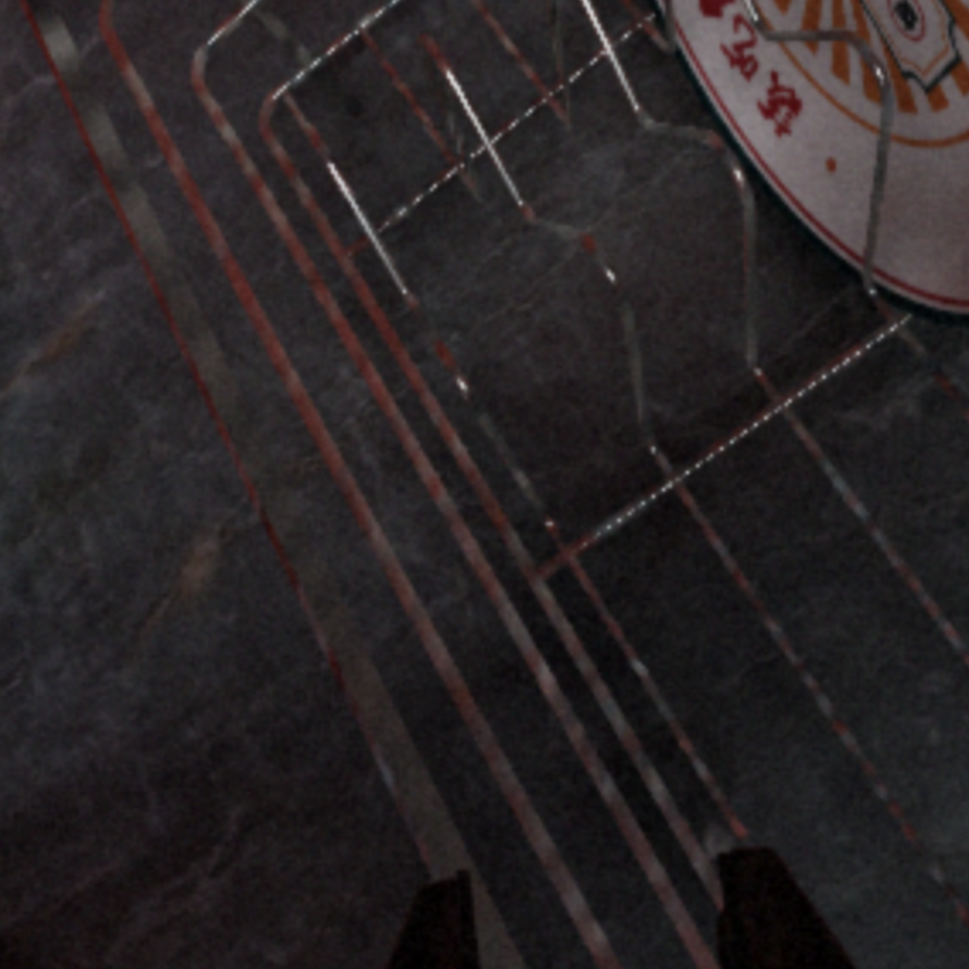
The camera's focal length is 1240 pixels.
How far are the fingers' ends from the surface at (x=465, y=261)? 0.272 metres from the fingertips.
